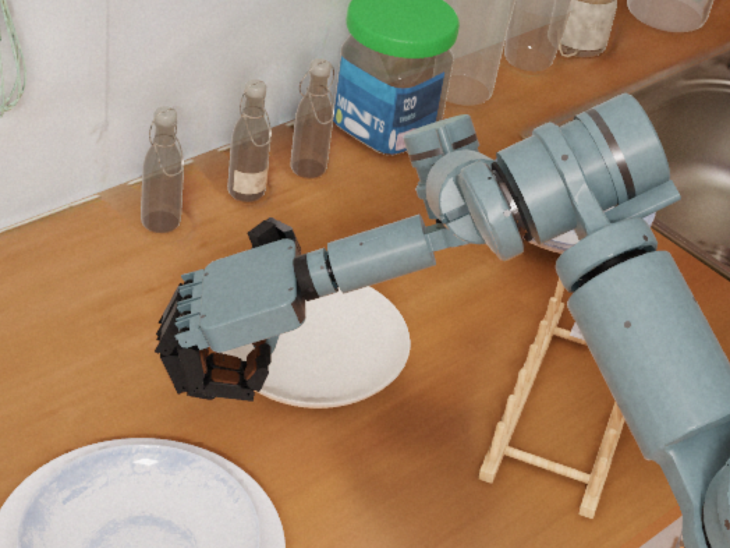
Depth of the light wooden dish rack at pixel column 527, row 373 from the viewer? Tell me briefly. Answer: Somewhere near 1.44m.
Work out how far point column 638, row 145 is from the camera's viewpoint. Tell me briefly. Answer: Around 1.00m.
Next: the blue patterned dish at pixel column 124, row 536 or the swing top bottle at pixel column 311, row 134, which is closer to the camera? Tell me briefly. Answer: Closer: the blue patterned dish
Which lies at a shorter distance from the camera: point column 716, row 303 or point column 672, row 200? Tell me briefly. Answer: Point column 672, row 200, I think.
In this picture, how far from the camera is point column 375, row 190? Tell me briefly. Answer: Close to 1.75m.
Estimate depth: point column 502, row 138. Tell me briefly. Answer: Looks like 1.87m.
Compute the depth of point column 481, row 523 in camera coordinates. Answer in a sentence. Answer: Its depth is about 1.36m.
